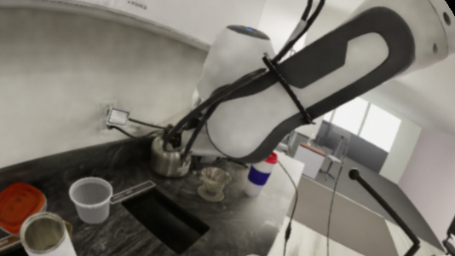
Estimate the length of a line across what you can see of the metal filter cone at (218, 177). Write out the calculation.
Physical span ≈ 10.4 cm
Edges: (201, 171), (229, 181)
Span in the image = √((229 − 201)² + (181 − 171)²) = 30 px
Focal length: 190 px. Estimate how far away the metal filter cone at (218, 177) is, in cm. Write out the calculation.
Distance from the camera = focal length × physical span / span in the image = 190 × 10.4 / 30 = 65.9 cm
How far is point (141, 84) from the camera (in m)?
0.634
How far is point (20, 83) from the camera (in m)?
0.272
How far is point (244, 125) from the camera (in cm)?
18.4
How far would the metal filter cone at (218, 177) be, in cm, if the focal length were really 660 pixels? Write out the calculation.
Distance from the camera = focal length × physical span / span in the image = 660 × 10.4 / 30 = 228.8 cm
